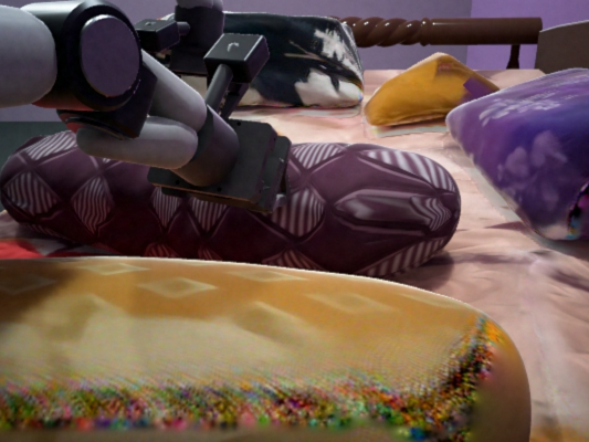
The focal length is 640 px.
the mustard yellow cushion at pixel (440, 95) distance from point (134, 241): 63.3 cm
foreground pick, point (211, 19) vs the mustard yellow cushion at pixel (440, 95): point (211, 19)
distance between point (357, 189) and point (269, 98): 62.7 cm
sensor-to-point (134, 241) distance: 68.8 cm
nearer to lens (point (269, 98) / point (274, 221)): point (274, 221)
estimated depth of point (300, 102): 116.8 cm
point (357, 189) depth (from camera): 59.0 cm
